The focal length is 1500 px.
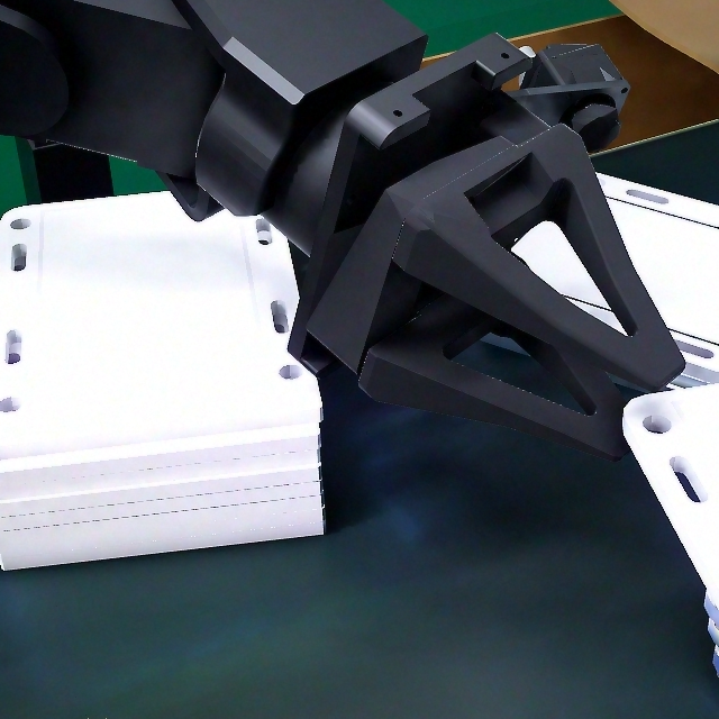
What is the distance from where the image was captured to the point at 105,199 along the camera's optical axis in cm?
57.3

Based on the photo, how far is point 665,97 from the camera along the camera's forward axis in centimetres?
148.9

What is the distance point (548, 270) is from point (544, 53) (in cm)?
11.0

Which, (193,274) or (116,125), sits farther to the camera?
(193,274)

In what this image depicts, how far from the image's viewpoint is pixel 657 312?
40.8 cm

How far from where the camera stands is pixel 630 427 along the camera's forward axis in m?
0.41

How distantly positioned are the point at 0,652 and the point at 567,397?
21.8 cm

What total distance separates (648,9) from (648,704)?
0.92 m

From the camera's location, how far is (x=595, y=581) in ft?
1.53

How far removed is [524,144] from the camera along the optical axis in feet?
1.36

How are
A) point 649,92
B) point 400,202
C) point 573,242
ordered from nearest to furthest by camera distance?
point 400,202 < point 573,242 < point 649,92

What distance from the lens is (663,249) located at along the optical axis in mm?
586

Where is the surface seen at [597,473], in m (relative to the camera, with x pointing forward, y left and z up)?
(0.508, -0.081, -0.039)

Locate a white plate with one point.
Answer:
(178, 471)

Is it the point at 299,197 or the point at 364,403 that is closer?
the point at 299,197

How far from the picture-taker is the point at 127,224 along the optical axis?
55.8 cm

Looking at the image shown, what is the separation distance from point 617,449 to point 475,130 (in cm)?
9.9

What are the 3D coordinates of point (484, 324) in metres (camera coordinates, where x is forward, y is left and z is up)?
(0.448, -0.038, 0.011)
